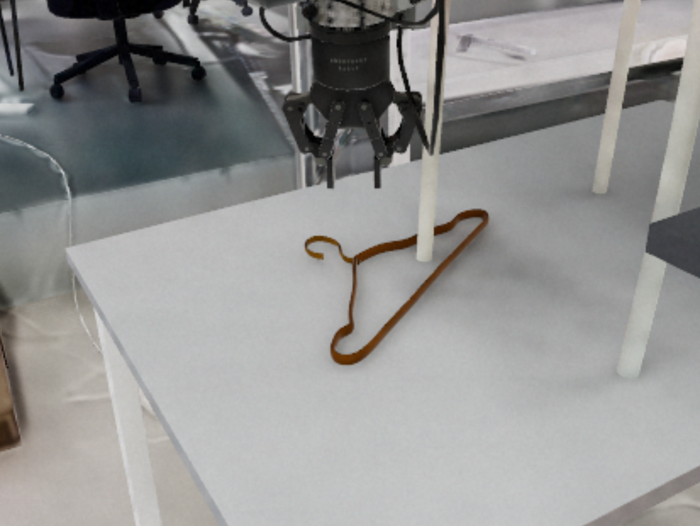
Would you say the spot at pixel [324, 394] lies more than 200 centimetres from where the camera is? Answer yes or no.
No.
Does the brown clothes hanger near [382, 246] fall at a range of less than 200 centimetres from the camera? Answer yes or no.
Yes.
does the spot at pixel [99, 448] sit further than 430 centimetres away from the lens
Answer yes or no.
No.
